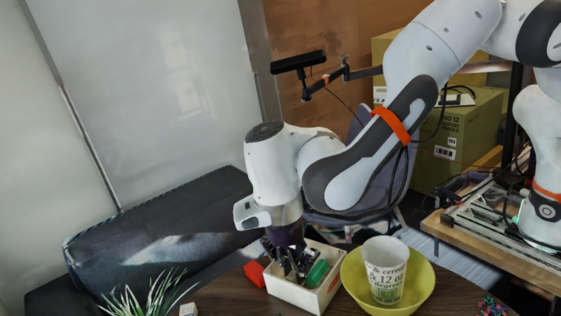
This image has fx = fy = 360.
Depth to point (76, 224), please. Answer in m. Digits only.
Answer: 1.76
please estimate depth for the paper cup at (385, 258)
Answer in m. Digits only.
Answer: 0.72
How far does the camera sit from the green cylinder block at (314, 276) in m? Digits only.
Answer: 0.76
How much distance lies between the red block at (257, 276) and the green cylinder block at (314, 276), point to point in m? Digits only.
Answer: 0.13
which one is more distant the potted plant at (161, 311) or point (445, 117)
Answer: point (445, 117)
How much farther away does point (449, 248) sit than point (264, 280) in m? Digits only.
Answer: 1.44
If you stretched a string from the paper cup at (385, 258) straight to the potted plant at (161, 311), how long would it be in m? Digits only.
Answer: 1.02
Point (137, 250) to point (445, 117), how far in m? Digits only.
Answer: 1.99
